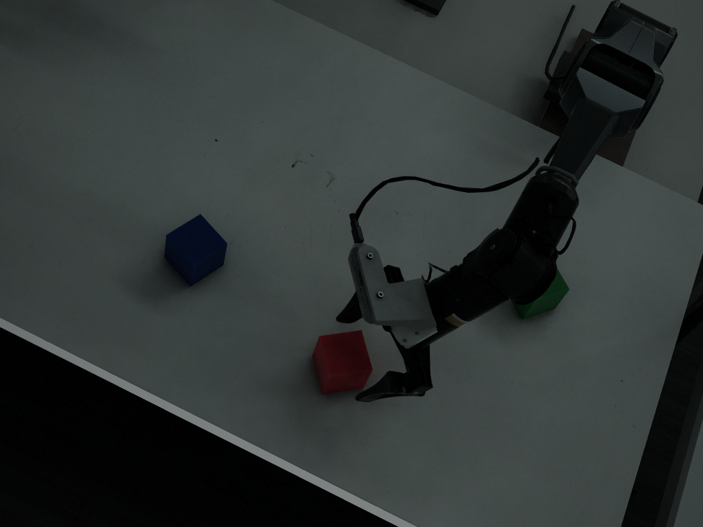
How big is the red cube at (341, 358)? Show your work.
Real size ~ 7.0 cm
Edge pixels: (337, 333), (346, 391)
Size in pixels = sqrt((346 - 337)**2 + (391 - 333)**2) = 59 px
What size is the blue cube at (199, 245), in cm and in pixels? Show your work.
Real size ~ 6.9 cm
Edge pixels: (174, 268), (216, 231)
Size in pixels = sqrt((216 - 174)**2 + (268 - 231)**2) = 56 px
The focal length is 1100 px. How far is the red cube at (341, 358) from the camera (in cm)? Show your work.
Distance from the camera = focal length * real size / size in pixels = 1100 * 7.0 / 59 = 130.5 cm
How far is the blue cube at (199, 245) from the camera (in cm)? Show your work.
Distance from the camera = focal length * real size / size in pixels = 1100 * 6.9 / 56 = 135.5 cm
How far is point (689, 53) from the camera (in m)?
1.71
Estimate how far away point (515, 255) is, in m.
1.07
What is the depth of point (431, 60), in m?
1.59
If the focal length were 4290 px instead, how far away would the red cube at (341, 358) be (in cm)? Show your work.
Distance from the camera = focal length * real size / size in pixels = 4290 * 7.0 / 59 = 509.0 cm
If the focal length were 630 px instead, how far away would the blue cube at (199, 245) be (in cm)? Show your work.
Distance from the camera = focal length * real size / size in pixels = 630 * 6.9 / 56 = 77.6 cm
